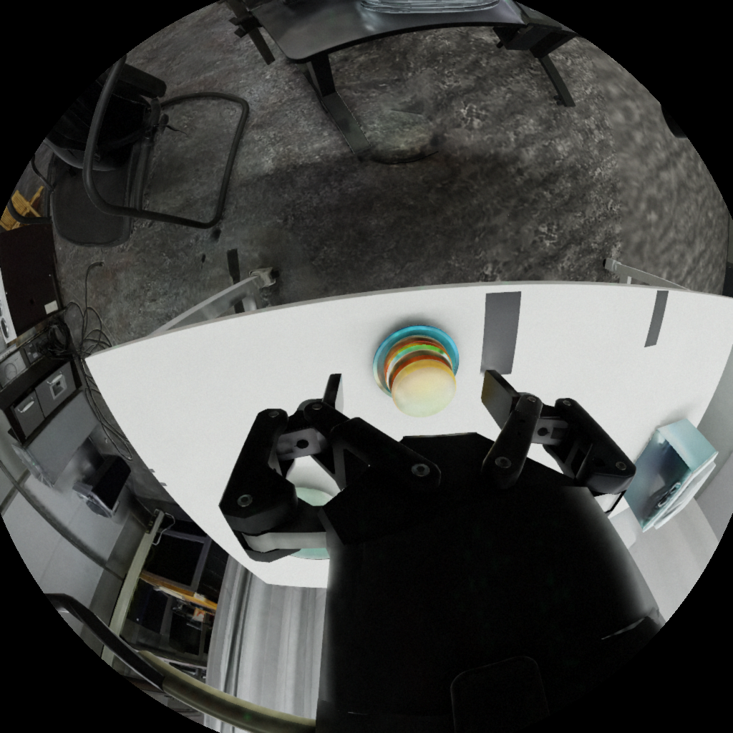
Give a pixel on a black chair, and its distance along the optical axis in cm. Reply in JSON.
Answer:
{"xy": [115, 196], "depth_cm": 39.7}

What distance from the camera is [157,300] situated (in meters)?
1.000

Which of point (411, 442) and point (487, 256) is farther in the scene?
point (487, 256)

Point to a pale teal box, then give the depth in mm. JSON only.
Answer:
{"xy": [645, 498], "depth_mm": 402}

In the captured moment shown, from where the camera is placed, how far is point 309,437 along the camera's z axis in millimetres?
111

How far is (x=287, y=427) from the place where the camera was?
110 millimetres

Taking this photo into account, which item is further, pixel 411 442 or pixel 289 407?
pixel 289 407

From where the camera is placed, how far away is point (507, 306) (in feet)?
0.896

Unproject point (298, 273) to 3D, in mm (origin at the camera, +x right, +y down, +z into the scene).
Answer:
(-267, -362, 998)

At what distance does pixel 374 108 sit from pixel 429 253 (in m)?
0.627

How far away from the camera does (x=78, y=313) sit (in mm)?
967

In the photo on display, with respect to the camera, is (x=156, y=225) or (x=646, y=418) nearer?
(x=646, y=418)

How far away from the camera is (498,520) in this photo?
36 mm

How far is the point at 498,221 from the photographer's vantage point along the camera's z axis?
90.2cm

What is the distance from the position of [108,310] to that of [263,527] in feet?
5.589

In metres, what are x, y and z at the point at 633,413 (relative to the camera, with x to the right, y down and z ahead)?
(0.583, 0.102, 0.381)

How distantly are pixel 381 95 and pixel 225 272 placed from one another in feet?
3.110

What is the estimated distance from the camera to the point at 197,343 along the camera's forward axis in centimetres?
28.3

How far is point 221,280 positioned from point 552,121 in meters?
1.639
